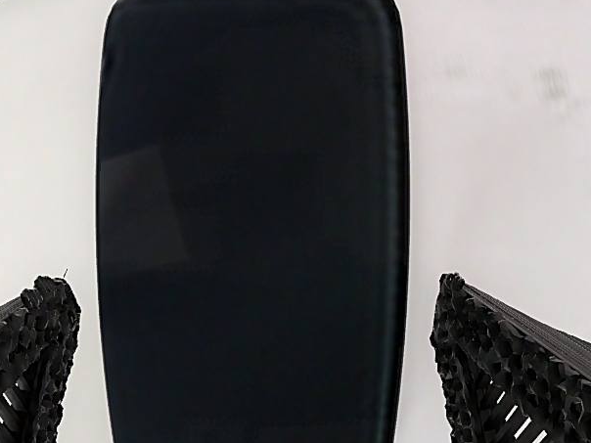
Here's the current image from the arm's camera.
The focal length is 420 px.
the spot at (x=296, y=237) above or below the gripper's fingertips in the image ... above
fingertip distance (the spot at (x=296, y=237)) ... 0.8 inches
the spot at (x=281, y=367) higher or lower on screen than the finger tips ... lower
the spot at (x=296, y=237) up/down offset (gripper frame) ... up: 0.5 inches
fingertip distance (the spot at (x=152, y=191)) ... 1.4 inches
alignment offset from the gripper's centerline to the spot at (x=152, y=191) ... left: 1.0 inches, then up: 0.9 inches
